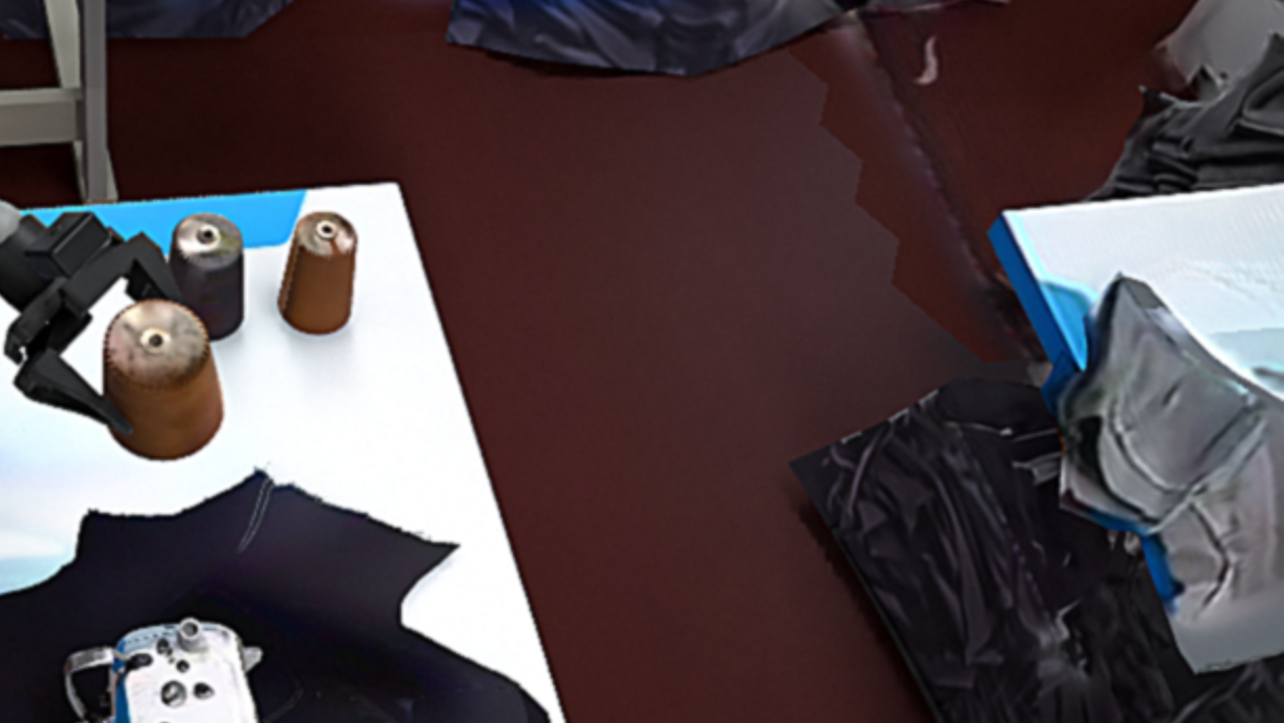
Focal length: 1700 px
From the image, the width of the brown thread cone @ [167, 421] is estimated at 0.077 m.
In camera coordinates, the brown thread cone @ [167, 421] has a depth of 1.145 m.
